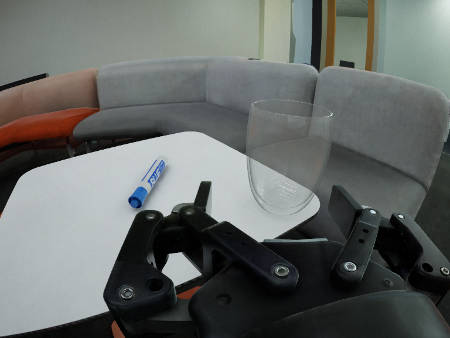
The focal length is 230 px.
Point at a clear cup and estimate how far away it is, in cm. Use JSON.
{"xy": [283, 151], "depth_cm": 19.1}
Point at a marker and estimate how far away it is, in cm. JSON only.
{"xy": [161, 163], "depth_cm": 32.9}
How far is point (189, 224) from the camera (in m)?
0.101
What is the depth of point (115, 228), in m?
0.223
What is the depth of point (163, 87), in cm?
191.3
